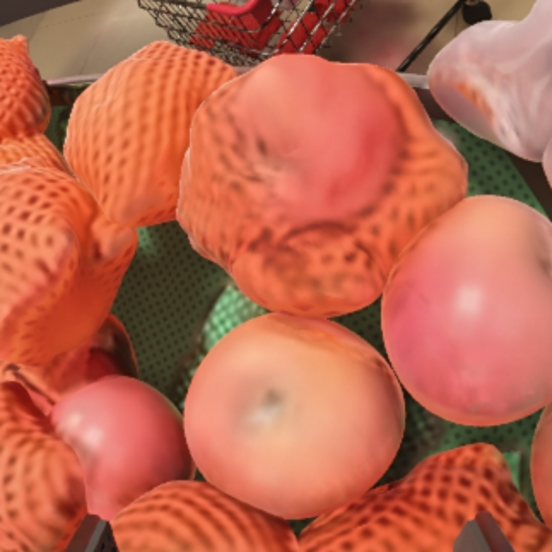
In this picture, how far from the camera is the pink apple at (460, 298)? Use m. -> 0.115 meters
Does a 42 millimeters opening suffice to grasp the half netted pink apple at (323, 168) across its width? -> no
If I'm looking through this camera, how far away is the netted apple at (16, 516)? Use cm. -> 12.7 centimeters
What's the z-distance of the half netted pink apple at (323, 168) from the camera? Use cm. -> 14.8 centimeters
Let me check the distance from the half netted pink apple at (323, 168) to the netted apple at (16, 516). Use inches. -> 6.8 inches
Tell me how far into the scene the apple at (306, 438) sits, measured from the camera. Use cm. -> 13.1 centimeters
